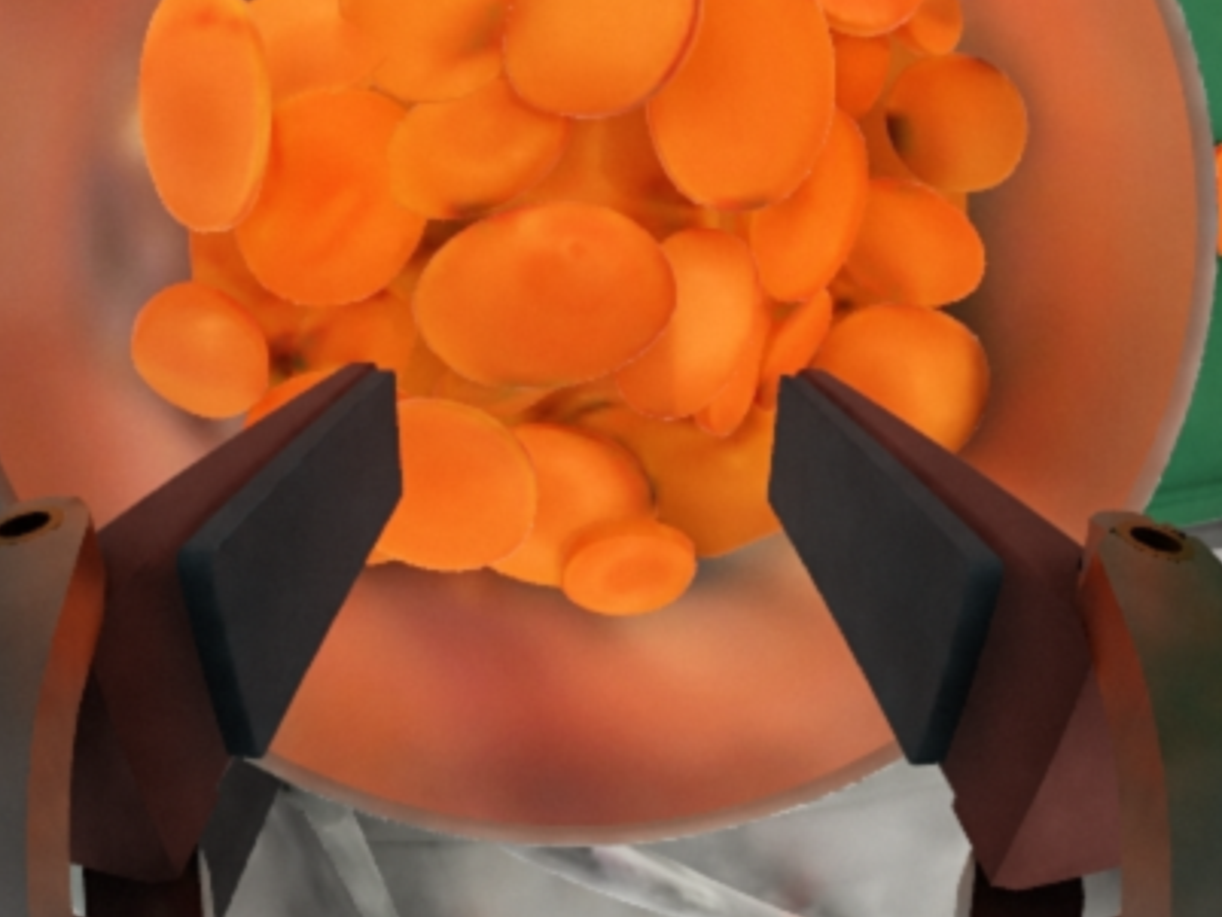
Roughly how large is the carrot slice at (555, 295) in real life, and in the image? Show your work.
True span ≈ 4.5 cm
Edge pixels: (414, 295), (675, 295)
Apparent span = 675 − 414 = 261 px
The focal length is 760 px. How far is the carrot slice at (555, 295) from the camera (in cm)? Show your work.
Depth = focal length × true span ÷ apparent span = 760 × 4.5 ÷ 261 = 13.1 cm
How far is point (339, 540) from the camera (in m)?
0.080
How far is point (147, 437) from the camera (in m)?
0.150
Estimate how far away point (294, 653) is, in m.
0.066
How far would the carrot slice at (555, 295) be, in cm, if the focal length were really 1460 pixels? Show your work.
Depth = focal length × true span ÷ apparent span = 1460 × 4.5 ÷ 261 = 25.2 cm
